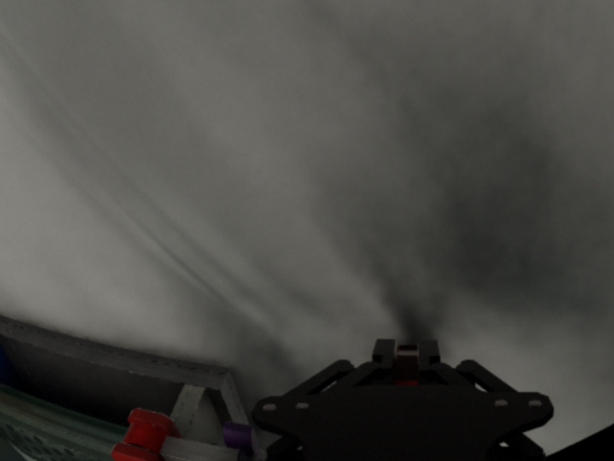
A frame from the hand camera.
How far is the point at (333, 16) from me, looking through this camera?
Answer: roughly 0.152 m
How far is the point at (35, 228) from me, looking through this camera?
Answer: roughly 0.244 m
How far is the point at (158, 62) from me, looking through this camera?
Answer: roughly 0.176 m
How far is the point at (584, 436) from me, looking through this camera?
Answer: roughly 0.246 m
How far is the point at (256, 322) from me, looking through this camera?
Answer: roughly 0.238 m
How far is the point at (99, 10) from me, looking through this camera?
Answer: roughly 0.170 m
